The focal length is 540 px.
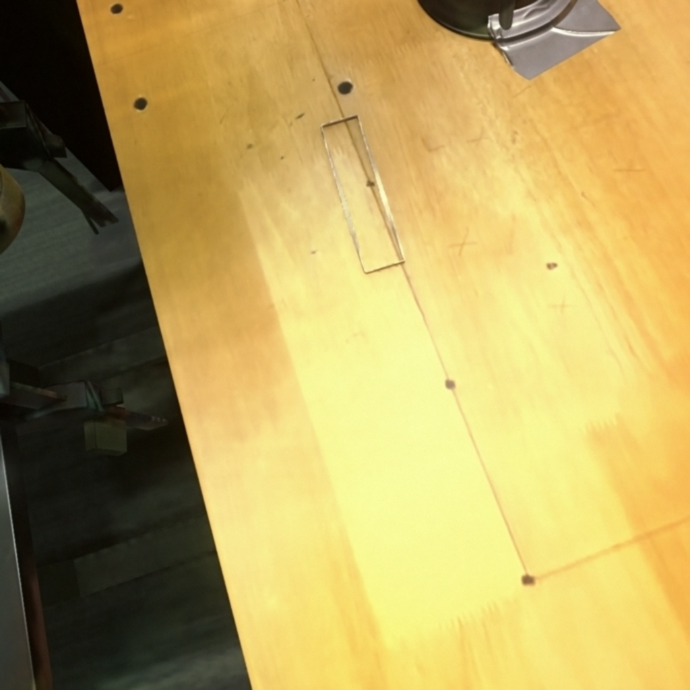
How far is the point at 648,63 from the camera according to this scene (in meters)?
0.326

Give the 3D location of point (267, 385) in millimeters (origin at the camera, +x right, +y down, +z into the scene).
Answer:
(-42, 22, 299)

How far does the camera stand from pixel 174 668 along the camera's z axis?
1.069m

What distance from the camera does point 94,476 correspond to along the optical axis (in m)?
1.176

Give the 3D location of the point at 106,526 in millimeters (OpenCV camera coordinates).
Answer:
(-504, 383, 1148)

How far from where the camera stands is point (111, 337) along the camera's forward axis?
1.252 metres

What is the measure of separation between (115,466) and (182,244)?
0.996 m

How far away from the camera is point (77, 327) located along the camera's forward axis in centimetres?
126.5

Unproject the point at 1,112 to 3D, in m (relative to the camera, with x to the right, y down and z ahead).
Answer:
(-0.261, -0.176, 0.414)

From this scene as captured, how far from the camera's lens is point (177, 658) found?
1.073 m

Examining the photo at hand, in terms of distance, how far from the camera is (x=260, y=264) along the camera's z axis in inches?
12.48

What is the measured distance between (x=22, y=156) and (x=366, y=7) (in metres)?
0.299

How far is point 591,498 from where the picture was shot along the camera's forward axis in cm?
27.0

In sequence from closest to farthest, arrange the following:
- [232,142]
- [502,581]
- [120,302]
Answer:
[502,581]
[232,142]
[120,302]

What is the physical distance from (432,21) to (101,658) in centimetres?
123.7

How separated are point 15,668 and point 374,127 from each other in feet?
1.200

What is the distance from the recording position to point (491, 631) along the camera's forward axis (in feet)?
0.853

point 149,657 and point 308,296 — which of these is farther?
point 149,657

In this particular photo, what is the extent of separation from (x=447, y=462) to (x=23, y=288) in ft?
4.356

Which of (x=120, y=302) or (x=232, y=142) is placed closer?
(x=232, y=142)

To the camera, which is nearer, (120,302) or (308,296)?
(308,296)

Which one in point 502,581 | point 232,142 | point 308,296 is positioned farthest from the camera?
point 232,142

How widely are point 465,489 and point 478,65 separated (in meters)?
0.254
